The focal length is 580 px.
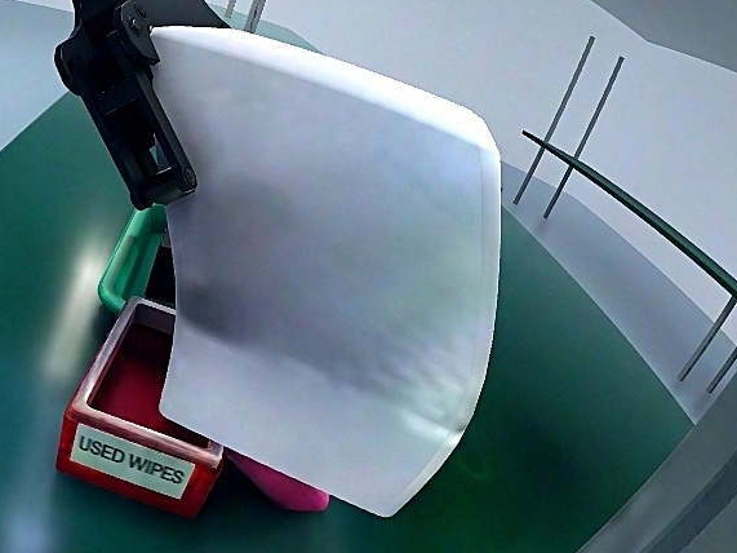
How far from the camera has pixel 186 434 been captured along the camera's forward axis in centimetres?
31.8

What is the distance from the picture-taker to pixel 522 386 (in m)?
0.59

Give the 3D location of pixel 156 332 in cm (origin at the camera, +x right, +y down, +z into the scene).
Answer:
(-13.3, 3.5, 35.0)

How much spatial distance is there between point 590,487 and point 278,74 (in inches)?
18.71

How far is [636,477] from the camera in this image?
0.55 m

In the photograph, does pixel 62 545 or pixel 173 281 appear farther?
pixel 173 281

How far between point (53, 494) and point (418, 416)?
0.19 m

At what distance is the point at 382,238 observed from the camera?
0.15 meters

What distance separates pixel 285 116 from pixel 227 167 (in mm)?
22

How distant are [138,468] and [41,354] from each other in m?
0.12

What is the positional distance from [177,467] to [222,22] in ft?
0.64

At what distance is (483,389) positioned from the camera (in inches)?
21.48

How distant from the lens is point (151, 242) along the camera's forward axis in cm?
49.5

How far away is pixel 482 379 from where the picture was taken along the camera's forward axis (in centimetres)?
17.1

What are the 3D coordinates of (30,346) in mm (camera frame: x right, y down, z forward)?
(-208, 43, 316)

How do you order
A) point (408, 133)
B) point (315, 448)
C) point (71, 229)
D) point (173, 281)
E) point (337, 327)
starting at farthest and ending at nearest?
point (71, 229) > point (173, 281) > point (315, 448) > point (337, 327) > point (408, 133)

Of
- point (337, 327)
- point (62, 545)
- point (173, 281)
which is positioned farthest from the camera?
point (173, 281)

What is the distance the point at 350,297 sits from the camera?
0.541 ft

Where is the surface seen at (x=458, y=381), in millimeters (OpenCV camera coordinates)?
(27, 30, 170)

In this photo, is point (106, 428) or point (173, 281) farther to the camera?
point (173, 281)

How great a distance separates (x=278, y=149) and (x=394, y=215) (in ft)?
0.11

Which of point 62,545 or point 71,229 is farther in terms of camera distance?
point 71,229

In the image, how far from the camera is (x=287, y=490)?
0.30 m
